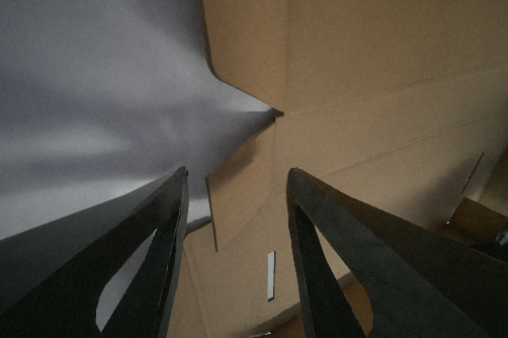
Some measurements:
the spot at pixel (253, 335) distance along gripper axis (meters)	0.02
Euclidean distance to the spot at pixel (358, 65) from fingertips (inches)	3
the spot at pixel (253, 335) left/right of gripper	right
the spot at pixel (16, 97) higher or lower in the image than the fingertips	higher
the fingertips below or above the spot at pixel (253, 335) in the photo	above
